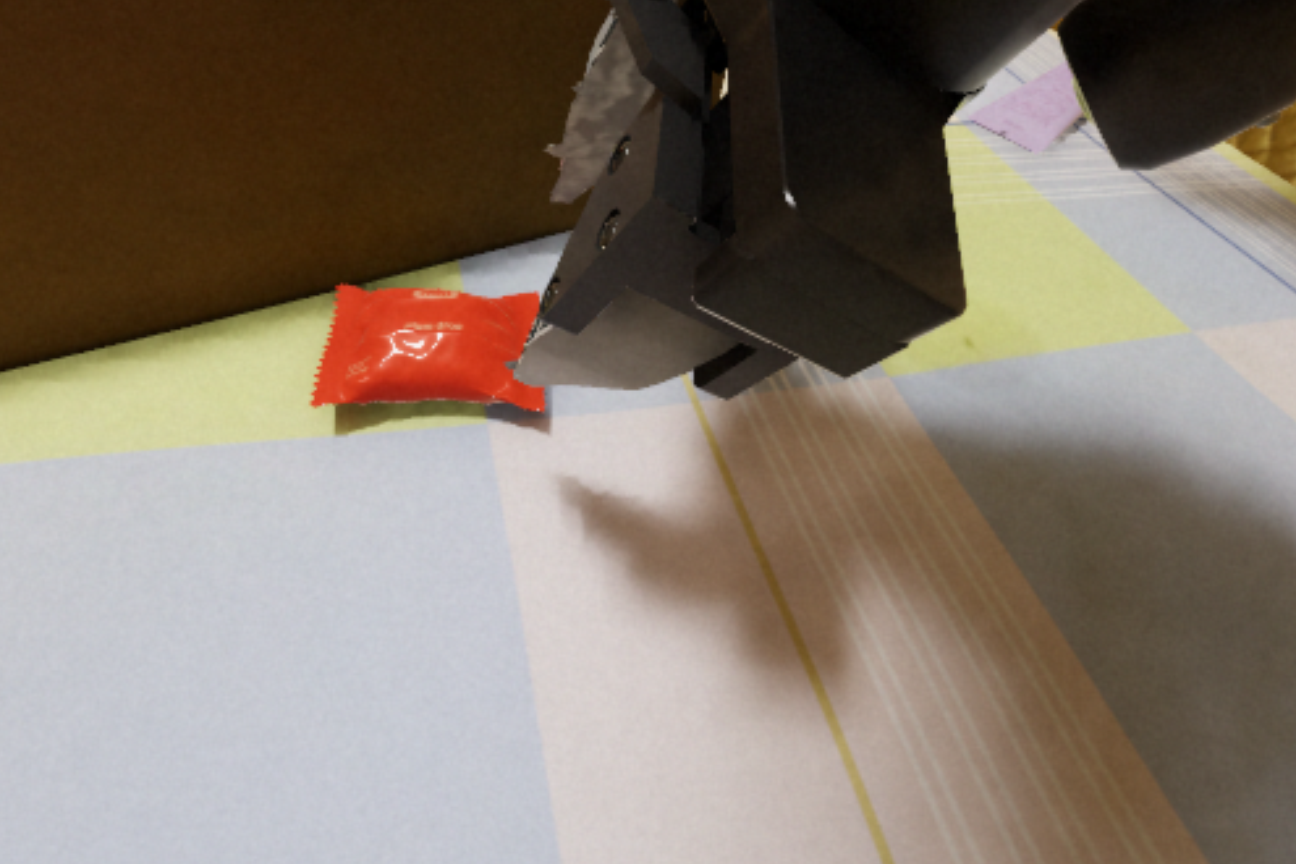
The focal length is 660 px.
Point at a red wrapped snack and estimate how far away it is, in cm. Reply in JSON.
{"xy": [438, 354], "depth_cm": 19.8}
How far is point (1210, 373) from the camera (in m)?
0.260
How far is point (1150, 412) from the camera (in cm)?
24.3
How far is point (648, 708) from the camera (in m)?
0.161
